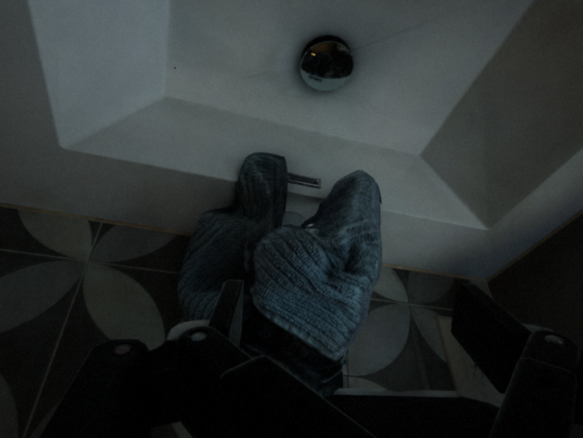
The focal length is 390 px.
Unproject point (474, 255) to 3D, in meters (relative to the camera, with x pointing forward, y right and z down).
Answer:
(0.605, 0.283, 0.056)

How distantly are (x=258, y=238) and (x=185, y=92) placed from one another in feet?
0.767

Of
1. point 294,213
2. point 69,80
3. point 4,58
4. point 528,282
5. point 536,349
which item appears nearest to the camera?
point 536,349

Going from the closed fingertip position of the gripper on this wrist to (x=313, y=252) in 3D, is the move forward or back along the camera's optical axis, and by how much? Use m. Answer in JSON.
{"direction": "forward", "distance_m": 0.158}

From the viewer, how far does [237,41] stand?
1.522ft

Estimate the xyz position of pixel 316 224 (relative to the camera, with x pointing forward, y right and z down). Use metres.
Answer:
(0.399, 0.025, 0.006)

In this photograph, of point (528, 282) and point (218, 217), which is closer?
point (218, 217)

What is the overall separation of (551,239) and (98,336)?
61.0 cm

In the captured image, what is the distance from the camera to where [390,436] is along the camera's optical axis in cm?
7.8

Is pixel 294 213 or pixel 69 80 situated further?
pixel 294 213

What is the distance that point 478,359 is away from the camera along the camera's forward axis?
0.136 m

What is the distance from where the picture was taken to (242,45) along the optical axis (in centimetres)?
46.8

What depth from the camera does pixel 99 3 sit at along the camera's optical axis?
359 millimetres

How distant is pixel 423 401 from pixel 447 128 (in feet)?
1.740

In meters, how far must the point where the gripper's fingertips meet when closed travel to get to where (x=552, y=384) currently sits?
0.088

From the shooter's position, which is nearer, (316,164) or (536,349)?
(536,349)

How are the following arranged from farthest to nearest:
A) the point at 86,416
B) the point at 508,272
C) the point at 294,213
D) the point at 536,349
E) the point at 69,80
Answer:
the point at 508,272, the point at 294,213, the point at 69,80, the point at 536,349, the point at 86,416

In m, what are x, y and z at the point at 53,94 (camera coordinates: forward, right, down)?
(0.379, -0.230, -0.121)

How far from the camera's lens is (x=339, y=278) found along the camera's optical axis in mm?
324

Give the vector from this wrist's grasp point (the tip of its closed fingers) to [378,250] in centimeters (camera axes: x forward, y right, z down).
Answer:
(18.2, 5.5, -0.2)

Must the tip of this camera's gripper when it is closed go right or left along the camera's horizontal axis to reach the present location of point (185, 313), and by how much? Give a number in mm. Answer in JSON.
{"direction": "left", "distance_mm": 128}

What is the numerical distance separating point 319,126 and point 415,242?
0.718 ft

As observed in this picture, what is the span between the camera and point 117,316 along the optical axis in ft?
1.499

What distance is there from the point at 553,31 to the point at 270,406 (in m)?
0.510

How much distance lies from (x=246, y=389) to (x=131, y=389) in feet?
0.115

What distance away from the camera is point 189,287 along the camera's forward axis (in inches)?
15.85

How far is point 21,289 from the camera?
44.4cm
